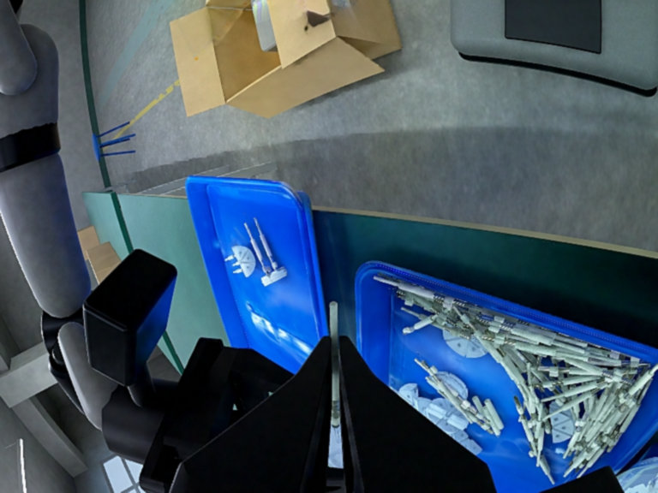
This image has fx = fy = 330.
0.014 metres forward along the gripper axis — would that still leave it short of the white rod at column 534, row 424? yes
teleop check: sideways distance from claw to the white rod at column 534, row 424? right 0.150 metres
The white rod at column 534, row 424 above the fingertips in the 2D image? no
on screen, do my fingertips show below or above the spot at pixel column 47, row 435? above
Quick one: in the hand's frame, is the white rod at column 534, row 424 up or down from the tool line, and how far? down 0.116 metres
